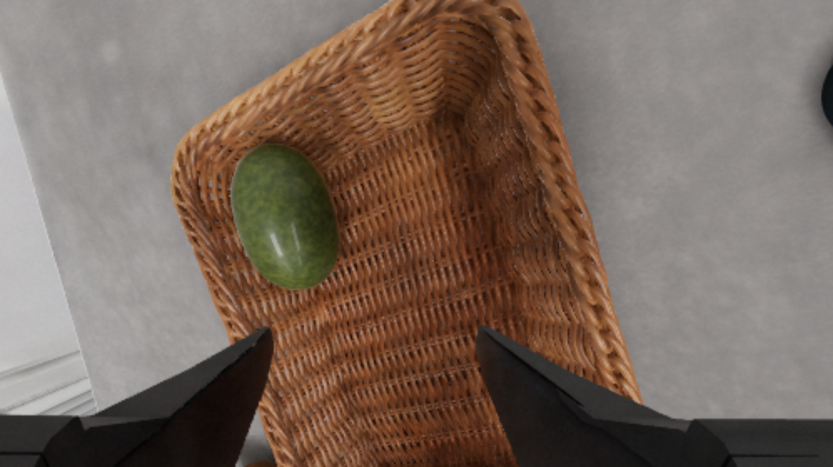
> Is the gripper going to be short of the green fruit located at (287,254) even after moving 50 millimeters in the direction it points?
yep
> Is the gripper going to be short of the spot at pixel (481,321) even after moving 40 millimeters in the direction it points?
yep
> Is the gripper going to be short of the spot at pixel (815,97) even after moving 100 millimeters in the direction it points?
nope
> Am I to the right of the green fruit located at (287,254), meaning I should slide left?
yep
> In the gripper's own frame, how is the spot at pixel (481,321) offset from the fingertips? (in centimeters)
right by 6.8 centimeters / down by 3.5 centimeters / forward by 7.6 centimeters
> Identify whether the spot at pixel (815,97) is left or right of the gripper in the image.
right
